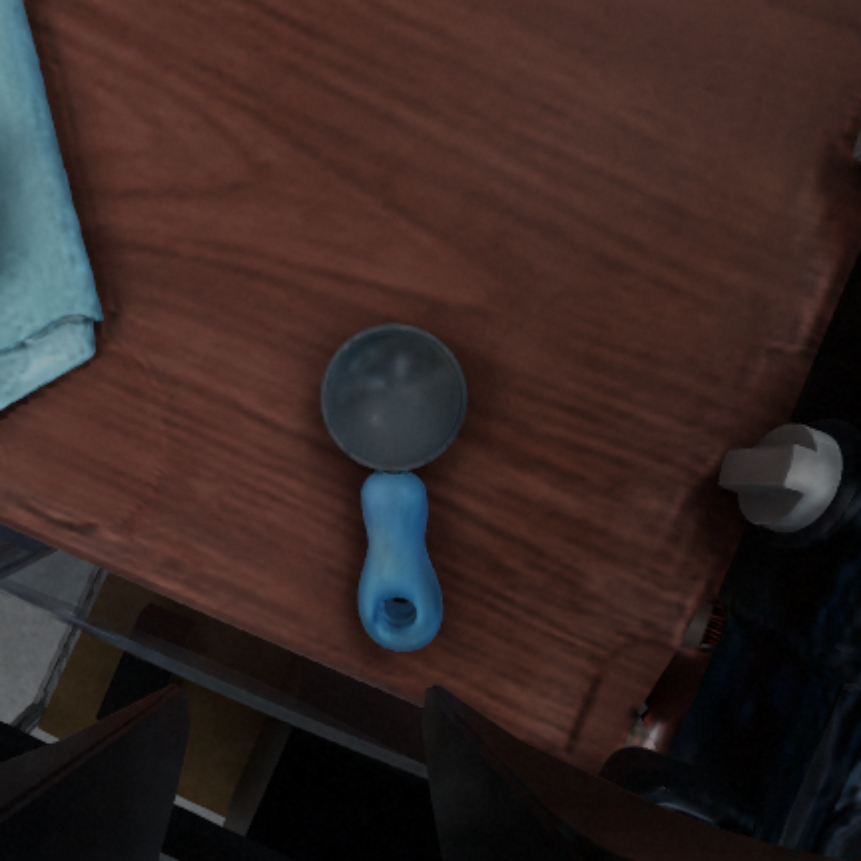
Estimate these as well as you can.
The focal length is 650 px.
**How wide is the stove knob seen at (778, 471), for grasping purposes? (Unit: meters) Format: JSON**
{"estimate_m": 0.027}

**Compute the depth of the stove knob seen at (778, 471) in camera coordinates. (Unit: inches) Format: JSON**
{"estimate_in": 6.1}

